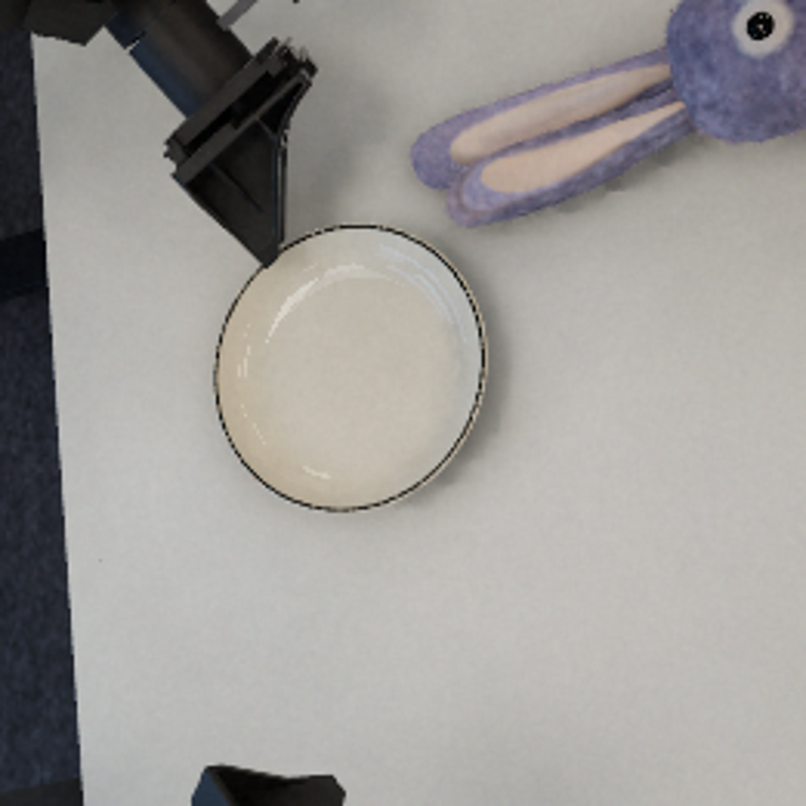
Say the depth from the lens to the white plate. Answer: Looks like 87.6 cm.
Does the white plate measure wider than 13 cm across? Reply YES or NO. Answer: YES.
